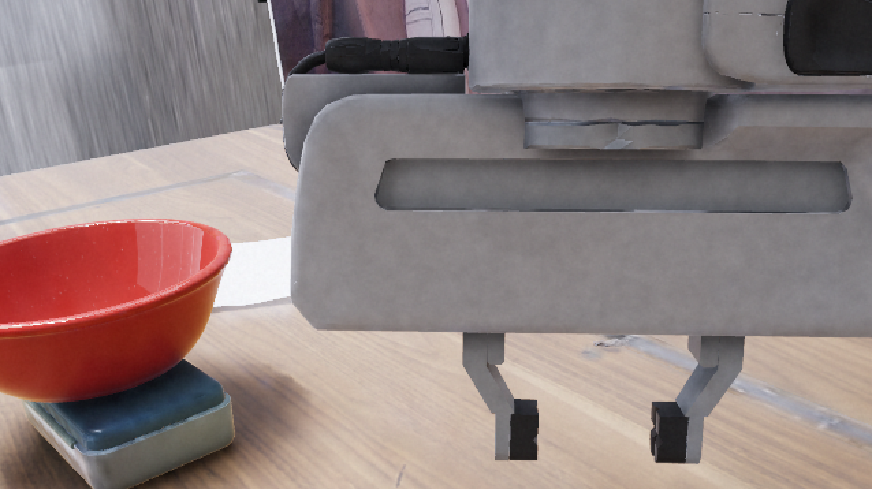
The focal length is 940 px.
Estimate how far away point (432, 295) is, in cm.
29.4
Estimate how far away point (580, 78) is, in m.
0.253
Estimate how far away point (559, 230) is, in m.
0.287
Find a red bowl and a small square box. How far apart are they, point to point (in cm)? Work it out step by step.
Red bowl: at (97, 283), depth ≈ 57.2 cm
Small square box: at (122, 424), depth ≈ 46.0 cm
Difference in the image plane ≈ 9.3 cm
Depth difference = 57.2 - 46.0 = 11.2 cm
Straight-line distance = sqrt(difference in the image plane^2 + depth difference^2) = sqrt(9.3^2 + 11.2^2) = 14.6 cm
